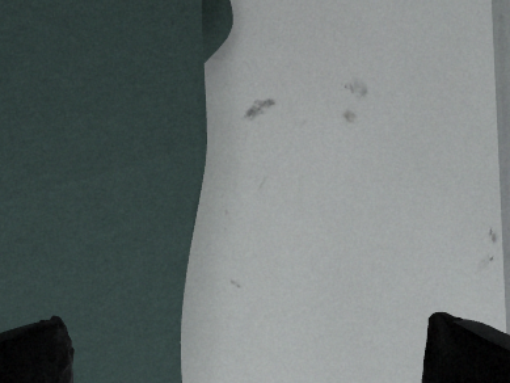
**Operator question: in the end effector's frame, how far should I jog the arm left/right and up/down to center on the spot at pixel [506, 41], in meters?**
right: 0.190 meters / up: 0.085 meters

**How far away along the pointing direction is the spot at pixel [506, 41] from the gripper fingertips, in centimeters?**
~33.4 centimeters

